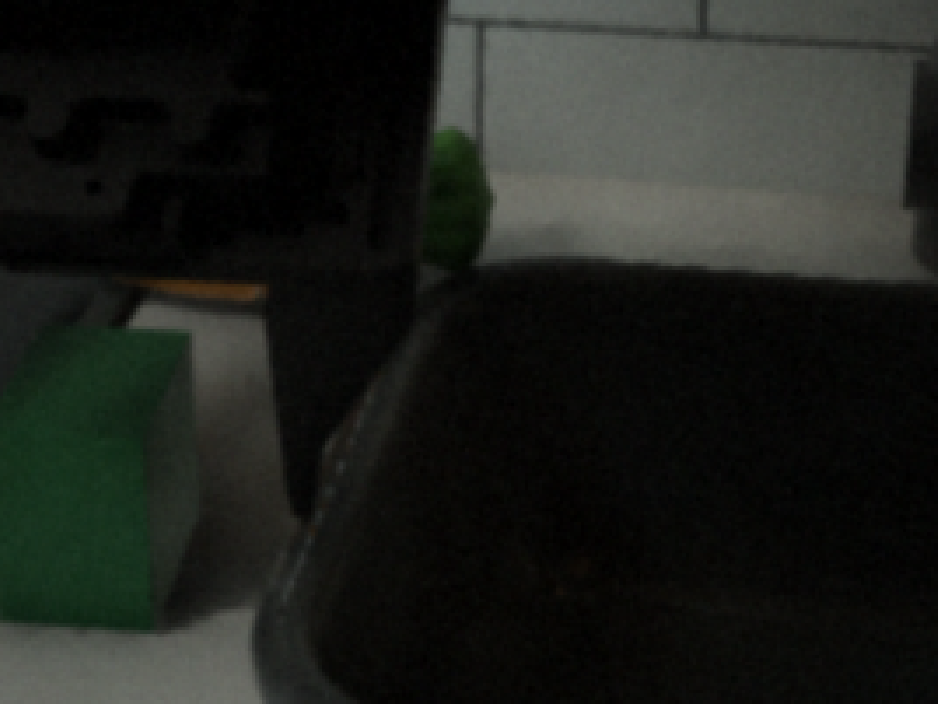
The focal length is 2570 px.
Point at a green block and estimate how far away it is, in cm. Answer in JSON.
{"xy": [75, 397], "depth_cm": 42.1}
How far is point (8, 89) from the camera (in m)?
0.352
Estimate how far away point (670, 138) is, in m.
0.578
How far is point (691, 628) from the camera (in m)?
0.520
